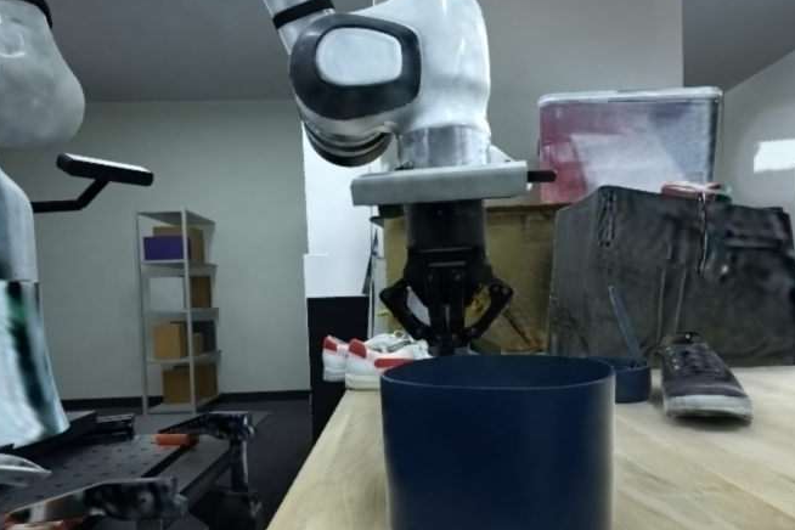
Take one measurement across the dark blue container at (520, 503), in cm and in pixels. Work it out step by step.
Actual size ≈ 12.2 cm
Edges: (385, 465), (614, 465)
Size in the image = 614 − 385 = 229 px
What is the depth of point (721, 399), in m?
0.483
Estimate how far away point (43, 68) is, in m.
0.474
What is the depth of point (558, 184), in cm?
123.9
